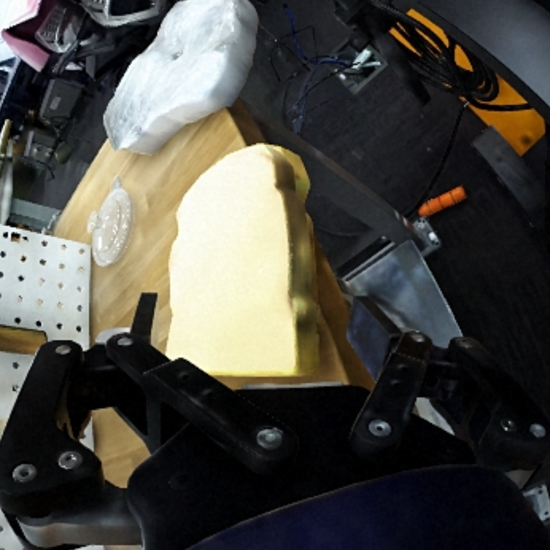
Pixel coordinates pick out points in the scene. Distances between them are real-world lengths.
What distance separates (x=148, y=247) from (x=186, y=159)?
9.3 centimetres

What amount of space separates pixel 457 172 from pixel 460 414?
0.91 metres

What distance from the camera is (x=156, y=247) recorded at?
34.3 centimetres

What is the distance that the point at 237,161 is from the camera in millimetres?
225

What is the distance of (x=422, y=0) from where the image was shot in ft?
0.52

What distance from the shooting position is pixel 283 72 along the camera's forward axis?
1345 mm

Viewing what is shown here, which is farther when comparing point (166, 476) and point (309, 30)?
point (309, 30)

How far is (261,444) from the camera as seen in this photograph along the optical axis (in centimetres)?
7.1

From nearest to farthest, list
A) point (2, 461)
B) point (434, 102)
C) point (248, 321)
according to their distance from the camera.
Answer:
1. point (2, 461)
2. point (248, 321)
3. point (434, 102)

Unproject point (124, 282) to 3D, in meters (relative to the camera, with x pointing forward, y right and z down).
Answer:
(0.373, -0.156, 0.008)

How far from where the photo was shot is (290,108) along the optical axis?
1.30 metres

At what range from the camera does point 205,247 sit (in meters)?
0.23

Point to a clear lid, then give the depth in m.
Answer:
(118,210), 0.379 m

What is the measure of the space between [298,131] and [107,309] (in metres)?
1.05

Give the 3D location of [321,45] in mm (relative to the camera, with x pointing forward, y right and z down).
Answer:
(1233, 213, -838)

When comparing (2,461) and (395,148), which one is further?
(395,148)

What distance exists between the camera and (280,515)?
1.63 inches

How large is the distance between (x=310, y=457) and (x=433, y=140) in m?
1.03
